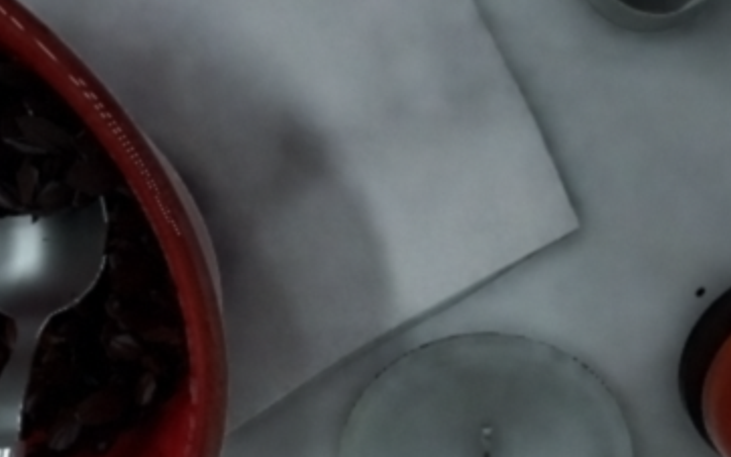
Looking through the camera, the spot at pixel (33,344) is about 5.9 inches away.
Depth comparison of the spot at pixel (85,45) and the spot at pixel (7,25): the farther is the spot at pixel (85,45).
The distance between the lens and the spot at pixel (497,403) is 6.0 inches.
distance from the spot at pixel (7,25) to the spot at pixel (85,45) is roughly 2.4 inches
The estimated distance from the spot at pixel (33,344) to the spot at pixel (27,170) is 1.8 inches.
